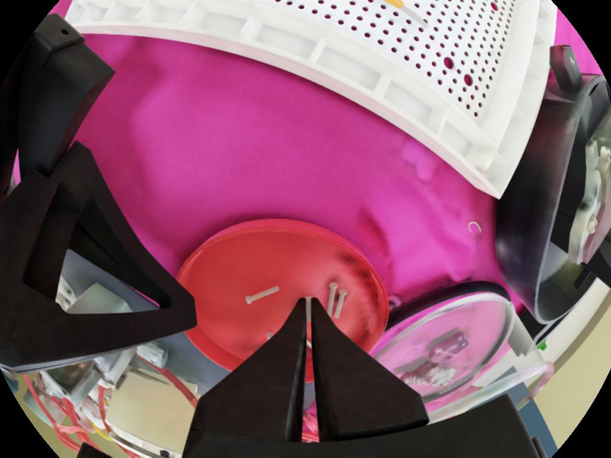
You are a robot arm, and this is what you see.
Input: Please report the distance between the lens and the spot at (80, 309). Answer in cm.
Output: 8.8 centimetres
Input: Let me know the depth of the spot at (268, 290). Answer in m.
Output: 0.103 metres
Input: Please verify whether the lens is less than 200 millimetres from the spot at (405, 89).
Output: Yes
